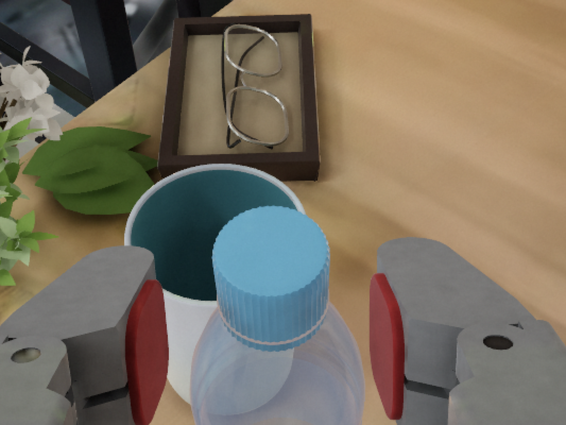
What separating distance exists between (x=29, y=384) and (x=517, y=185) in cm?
41.7

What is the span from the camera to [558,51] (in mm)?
600

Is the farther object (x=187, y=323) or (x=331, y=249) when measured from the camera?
(x=331, y=249)

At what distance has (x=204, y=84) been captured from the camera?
564mm

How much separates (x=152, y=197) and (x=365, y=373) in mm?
155

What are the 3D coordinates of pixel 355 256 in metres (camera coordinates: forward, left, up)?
(0.485, -0.043, -0.026)

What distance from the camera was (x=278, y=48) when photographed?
581mm

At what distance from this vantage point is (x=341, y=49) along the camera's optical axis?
606mm

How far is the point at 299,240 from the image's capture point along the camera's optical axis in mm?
213

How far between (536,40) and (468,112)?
97mm

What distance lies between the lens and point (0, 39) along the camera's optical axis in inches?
44.02

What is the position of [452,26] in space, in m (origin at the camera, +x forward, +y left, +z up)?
(0.621, -0.130, 0.143)

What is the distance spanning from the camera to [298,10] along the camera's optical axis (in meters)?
0.64

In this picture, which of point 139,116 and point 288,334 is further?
point 139,116

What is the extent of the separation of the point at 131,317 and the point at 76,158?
362 millimetres

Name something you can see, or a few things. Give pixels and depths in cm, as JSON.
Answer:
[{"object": "thin rimmed eyeglasses", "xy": [260, 123], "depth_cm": 52.4}]

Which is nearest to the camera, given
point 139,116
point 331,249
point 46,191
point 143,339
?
point 143,339

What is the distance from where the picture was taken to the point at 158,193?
0.37 meters
